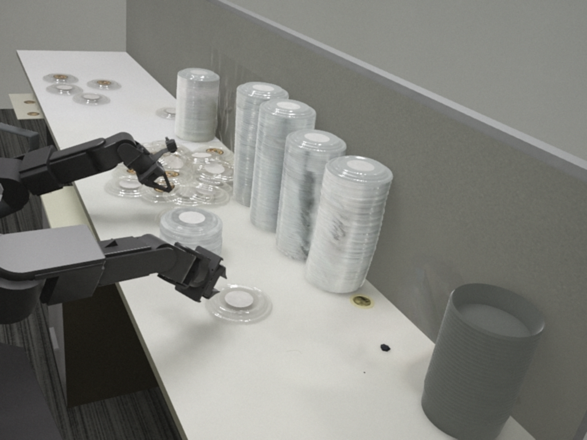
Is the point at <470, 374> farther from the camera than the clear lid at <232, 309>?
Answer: no
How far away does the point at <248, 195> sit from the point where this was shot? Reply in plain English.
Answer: Depth: 5.9 feet.
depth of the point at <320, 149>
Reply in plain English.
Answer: About 4.7 feet from the camera.
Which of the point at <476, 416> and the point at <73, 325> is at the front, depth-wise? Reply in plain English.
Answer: Should be the point at <476, 416>.
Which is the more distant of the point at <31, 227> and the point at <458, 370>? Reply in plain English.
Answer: Looks like the point at <31, 227>.
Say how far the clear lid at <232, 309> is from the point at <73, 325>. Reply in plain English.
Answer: Roughly 2.5 feet.
